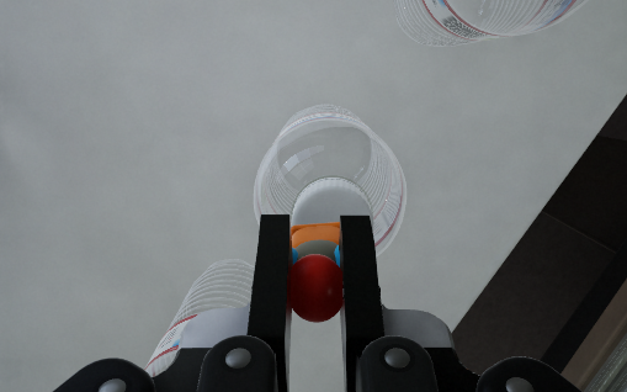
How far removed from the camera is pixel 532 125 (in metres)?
0.376

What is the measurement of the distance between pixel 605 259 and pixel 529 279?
6.30 inches

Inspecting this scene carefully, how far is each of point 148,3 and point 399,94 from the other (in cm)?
17.0

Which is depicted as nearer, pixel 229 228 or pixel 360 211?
pixel 360 211

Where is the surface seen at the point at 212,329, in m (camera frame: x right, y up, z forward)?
(-0.018, -0.024, 0.104)

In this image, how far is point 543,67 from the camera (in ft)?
1.209

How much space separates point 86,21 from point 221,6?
3.39 inches

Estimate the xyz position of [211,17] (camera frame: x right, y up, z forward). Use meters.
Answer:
(-0.065, 0.113, 0.362)

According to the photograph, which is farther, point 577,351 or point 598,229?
point 598,229

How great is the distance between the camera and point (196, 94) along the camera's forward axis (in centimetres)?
37.2

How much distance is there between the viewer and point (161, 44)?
365 mm

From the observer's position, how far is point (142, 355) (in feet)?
1.349

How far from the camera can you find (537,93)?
0.372 meters

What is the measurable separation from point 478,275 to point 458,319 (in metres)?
0.035

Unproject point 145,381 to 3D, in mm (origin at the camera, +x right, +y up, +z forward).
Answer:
(-26, -29, 88)

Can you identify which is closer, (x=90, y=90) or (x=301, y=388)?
(x=90, y=90)

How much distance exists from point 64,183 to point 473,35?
28.0 centimetres

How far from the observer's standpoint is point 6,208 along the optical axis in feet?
1.273

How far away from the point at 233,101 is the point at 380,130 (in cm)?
9.8

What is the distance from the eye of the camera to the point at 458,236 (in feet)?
1.287

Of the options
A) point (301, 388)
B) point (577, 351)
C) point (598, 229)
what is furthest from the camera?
point (598, 229)

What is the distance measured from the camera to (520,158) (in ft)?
1.250

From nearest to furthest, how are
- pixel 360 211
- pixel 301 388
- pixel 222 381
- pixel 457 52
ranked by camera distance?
pixel 222 381 → pixel 360 211 → pixel 457 52 → pixel 301 388
